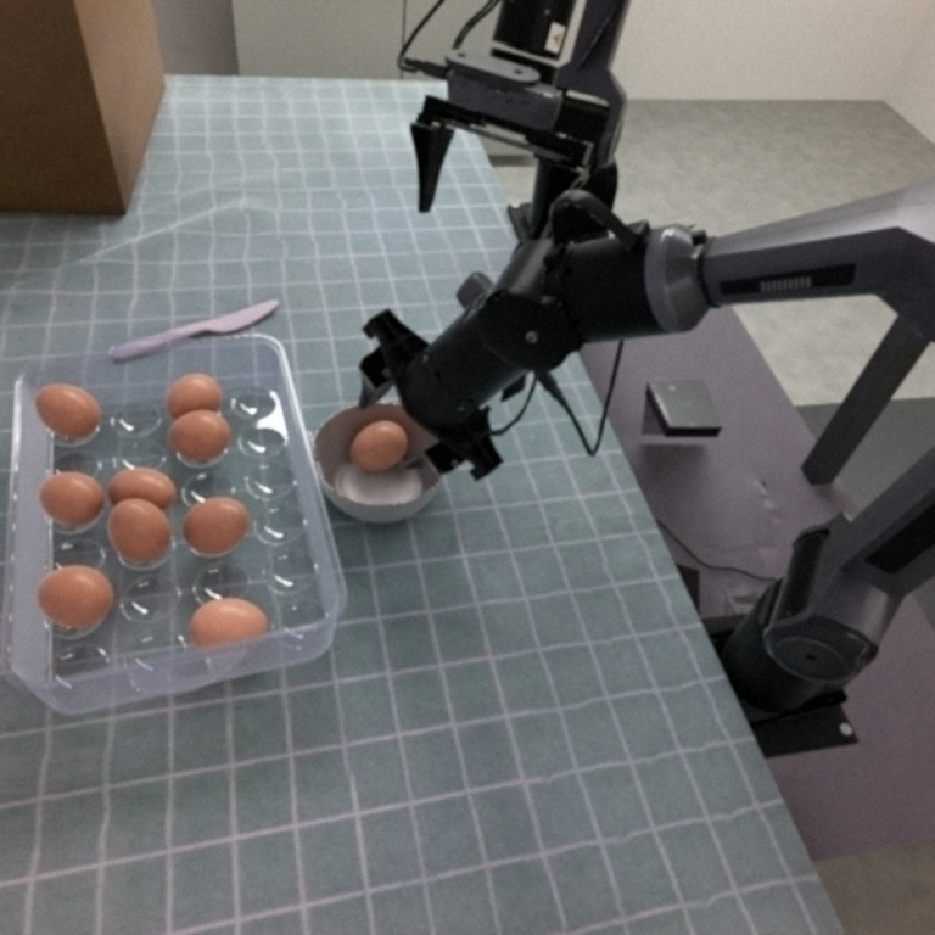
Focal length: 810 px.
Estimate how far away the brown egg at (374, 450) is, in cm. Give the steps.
Physical size: about 5.1 cm
Endpoints: (358, 467), (399, 426)
Size in the image = sqrt((399 - 358)^2 + (467 - 426)^2) = 58 px
Distance from the camera = focal length * physical size / size in the image = 810 * 5.1 / 58 = 71.2 cm
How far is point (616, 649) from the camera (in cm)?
63.5
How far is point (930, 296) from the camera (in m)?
0.330
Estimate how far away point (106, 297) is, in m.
0.842
